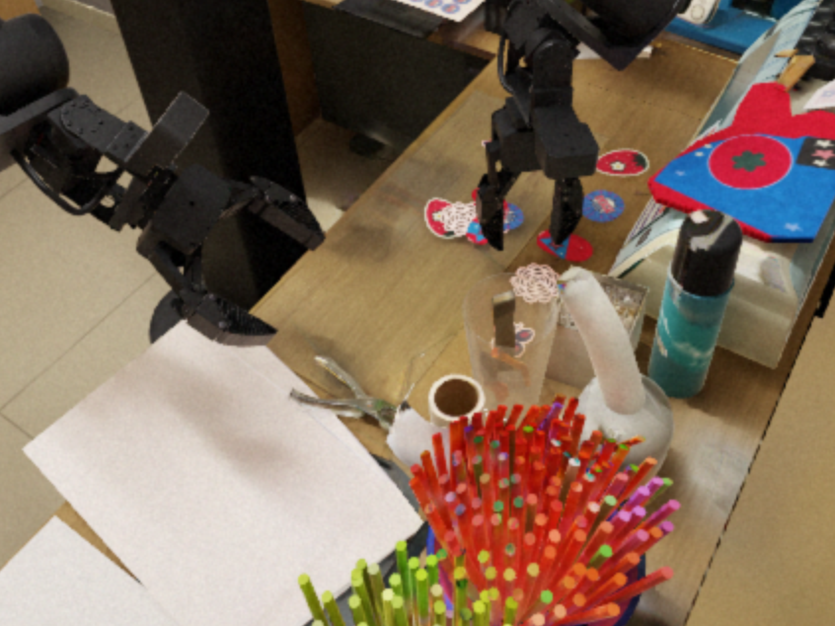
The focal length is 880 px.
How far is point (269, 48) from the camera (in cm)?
125.1
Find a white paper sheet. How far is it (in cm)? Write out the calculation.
Location: (261, 510)
Edges: (118, 557), (284, 392)
Apparent size = √((284 − 118)² + (557 − 392)²) = 234 px
True size ≈ 21.5 cm
Distance from the camera = focal length × true size ÷ apparent size = 880 × 21.5 ÷ 234 = 80.9 cm
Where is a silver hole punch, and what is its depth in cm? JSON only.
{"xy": [356, 409], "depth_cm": 89.1}
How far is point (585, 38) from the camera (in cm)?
81.6
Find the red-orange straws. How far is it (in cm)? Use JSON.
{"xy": [569, 609], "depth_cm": 58.2}
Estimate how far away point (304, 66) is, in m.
2.37
